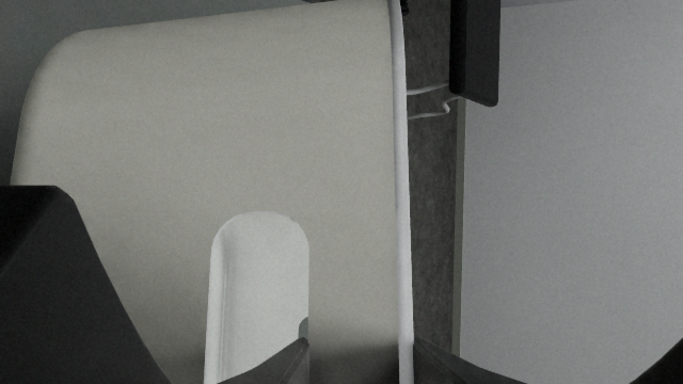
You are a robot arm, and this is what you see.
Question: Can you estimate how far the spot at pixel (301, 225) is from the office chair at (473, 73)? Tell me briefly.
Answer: Roughly 1902 mm.

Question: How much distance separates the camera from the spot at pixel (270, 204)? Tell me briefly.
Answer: Roughly 133 mm.

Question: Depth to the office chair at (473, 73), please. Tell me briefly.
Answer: The camera is 1949 mm from the office chair at (473, 73).

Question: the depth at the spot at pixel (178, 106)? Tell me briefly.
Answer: Its depth is about 140 mm.

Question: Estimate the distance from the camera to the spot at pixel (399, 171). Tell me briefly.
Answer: Somewhere near 132 mm.

